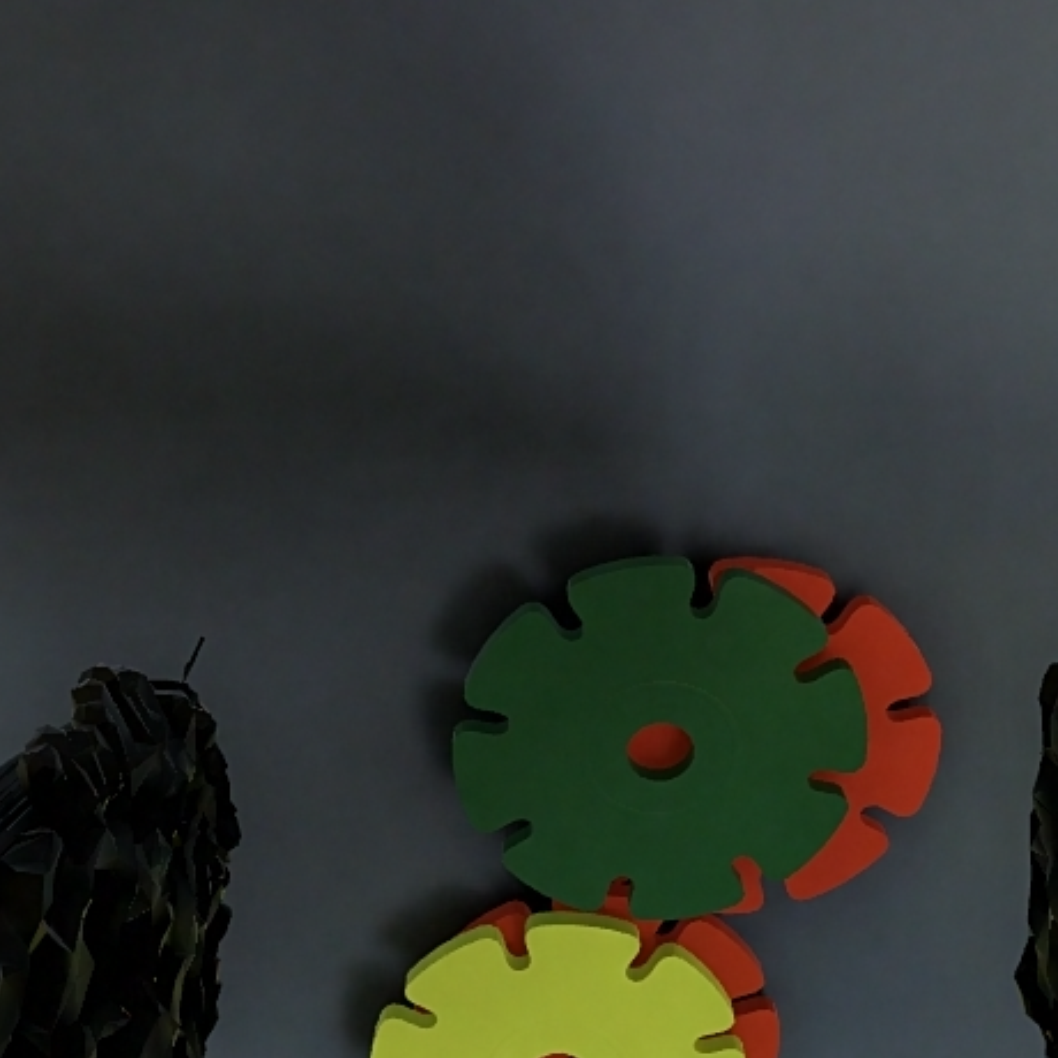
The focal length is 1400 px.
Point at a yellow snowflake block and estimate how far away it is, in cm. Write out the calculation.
Position in the image: (599, 1008)
Edges: (381, 1012), (733, 1012)
Size in pixels = 733 - 381 = 352 px
Actual size ≈ 3.1 cm
Distance from the camera = focal length · actual size / size in pixels = 1400 · 3.1 / 352 = 12.3 cm
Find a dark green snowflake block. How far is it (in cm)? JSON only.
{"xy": [578, 686], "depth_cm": 11.0}
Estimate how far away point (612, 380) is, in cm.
10.7
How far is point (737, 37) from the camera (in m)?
0.098
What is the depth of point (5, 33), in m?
0.096
